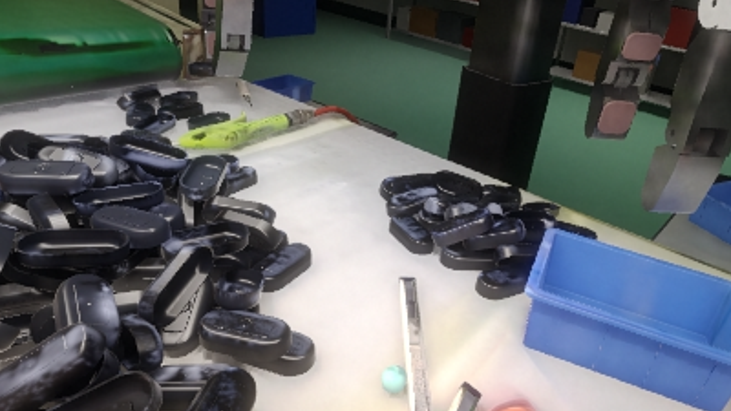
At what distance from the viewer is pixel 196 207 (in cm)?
46.6

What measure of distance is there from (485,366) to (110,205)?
289 mm

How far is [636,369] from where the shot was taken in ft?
1.033

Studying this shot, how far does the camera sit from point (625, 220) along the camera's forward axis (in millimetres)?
2085

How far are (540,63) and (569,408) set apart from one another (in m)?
0.749

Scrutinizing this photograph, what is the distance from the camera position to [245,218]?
16.08 inches

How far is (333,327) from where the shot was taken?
36.4 centimetres

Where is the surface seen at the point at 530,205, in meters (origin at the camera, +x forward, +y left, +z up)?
(0.514, -0.178, 0.000)

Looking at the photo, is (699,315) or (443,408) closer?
(443,408)

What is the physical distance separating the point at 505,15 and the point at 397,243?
594 mm

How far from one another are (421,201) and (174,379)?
0.883ft

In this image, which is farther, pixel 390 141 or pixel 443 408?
pixel 390 141

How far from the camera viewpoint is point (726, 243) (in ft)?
2.157

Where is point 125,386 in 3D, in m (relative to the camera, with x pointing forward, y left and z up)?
(0.275, 0.115, -0.088)

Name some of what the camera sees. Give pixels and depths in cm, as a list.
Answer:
- blue plastic bin (709, 338): 35.2 cm
- dark shell (66, 179): 39.2 cm

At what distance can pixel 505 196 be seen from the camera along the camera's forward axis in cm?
50.9

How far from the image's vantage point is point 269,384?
320 millimetres

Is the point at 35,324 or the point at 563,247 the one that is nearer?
the point at 35,324
